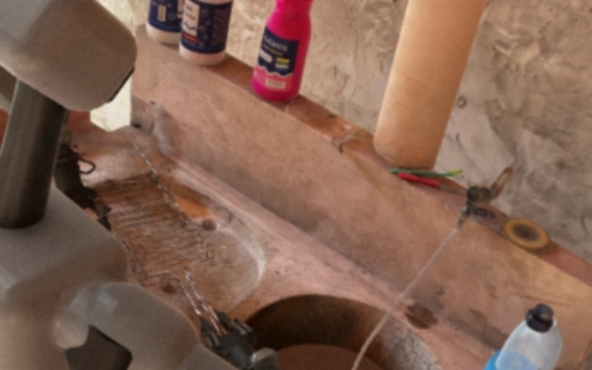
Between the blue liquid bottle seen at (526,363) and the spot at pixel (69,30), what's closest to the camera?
The spot at pixel (69,30) is closest.

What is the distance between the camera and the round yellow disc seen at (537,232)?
Its depth is about 4.7 ft.

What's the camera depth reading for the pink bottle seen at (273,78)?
5.4 ft.

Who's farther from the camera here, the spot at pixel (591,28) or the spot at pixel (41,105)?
The spot at pixel (591,28) is the farther one.

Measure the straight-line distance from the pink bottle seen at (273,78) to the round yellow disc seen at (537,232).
Just about 2.1 ft.

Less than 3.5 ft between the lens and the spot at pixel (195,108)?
No

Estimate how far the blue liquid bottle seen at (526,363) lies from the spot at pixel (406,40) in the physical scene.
About 2.0 ft apart.

